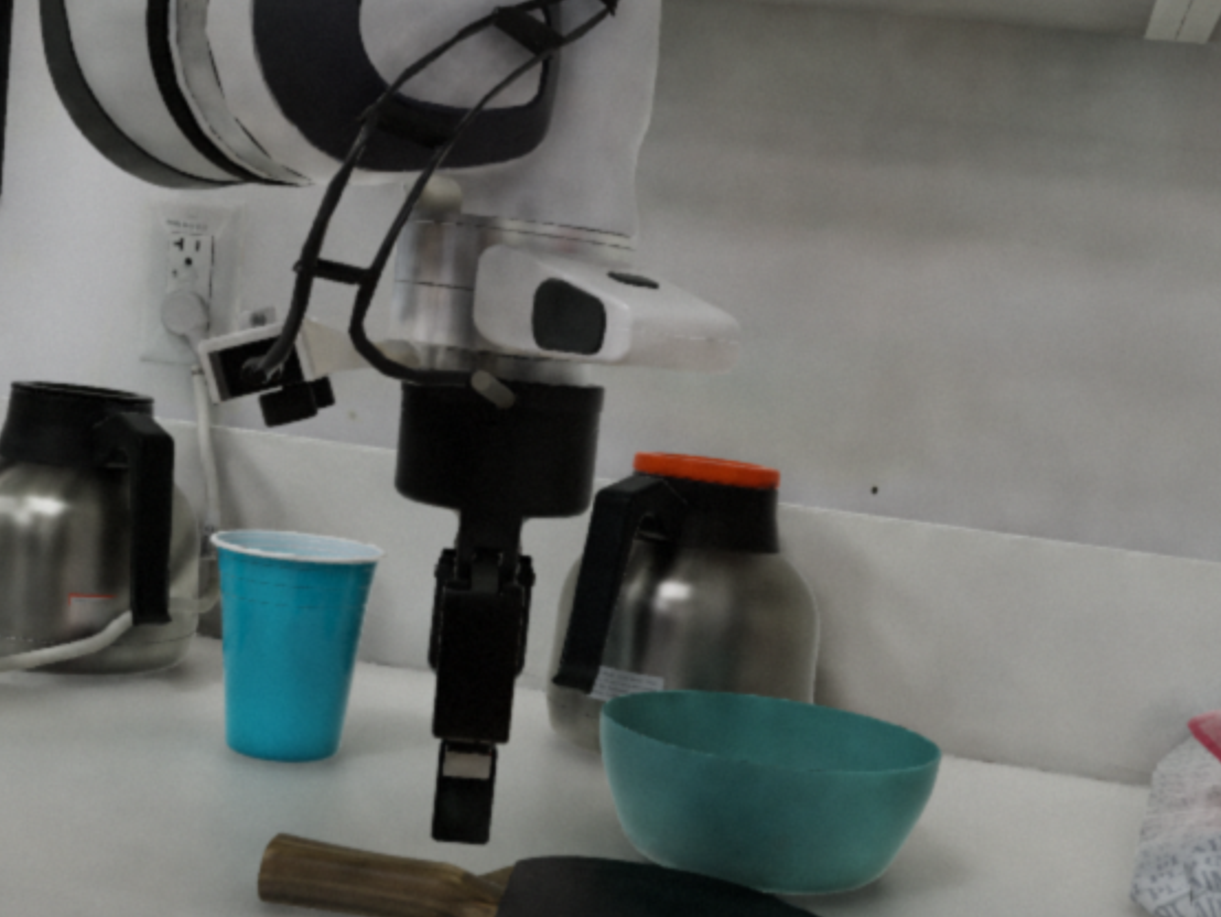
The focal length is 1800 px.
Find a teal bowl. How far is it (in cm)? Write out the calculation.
Location: (807, 816)
Opposite edges: (604, 767), (918, 819)
Apparent span = sqrt((918 - 604)^2 + (819 - 767)^2) = 318 px
Physical span ≈ 15.2 cm
Depth = focal length * physical span / apparent span = 1800 * 15.2 / 318 = 86.0 cm
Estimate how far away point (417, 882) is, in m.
0.746
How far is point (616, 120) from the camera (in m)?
0.630
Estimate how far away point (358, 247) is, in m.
1.262
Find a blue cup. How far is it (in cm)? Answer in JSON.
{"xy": [292, 717], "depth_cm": 97.2}
